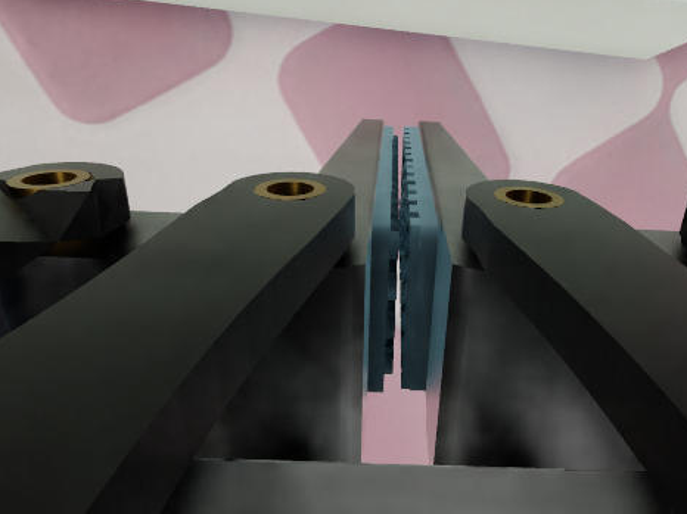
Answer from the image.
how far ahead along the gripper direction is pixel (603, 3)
~0.068 metres.
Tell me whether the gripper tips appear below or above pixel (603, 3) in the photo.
Below.
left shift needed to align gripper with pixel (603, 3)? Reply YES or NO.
NO.
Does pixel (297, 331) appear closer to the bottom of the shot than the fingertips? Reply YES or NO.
YES.
